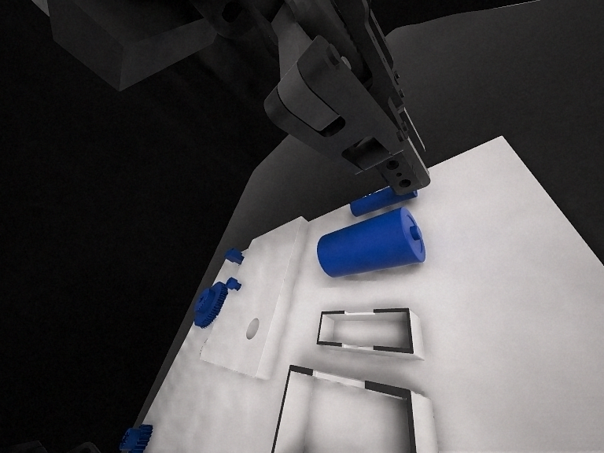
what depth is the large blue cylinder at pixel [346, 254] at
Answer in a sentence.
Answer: In camera coordinates, the large blue cylinder at pixel [346, 254] has a depth of 0.122 meters.
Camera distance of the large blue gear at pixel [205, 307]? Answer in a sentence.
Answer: The camera is separated from the large blue gear at pixel [205, 307] by 0.268 meters.
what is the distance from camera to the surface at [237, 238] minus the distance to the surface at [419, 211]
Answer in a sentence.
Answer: From the camera, the surface at [237, 238] is more distant than the surface at [419, 211] by 0.280 meters.
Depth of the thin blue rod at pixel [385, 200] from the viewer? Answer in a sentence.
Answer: The thin blue rod at pixel [385, 200] is at a depth of 0.152 meters.
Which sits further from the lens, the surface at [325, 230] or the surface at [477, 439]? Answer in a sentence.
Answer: Ranking the surface at [477, 439] and the surface at [325, 230] by depth, the farther comes out as the surface at [325, 230].
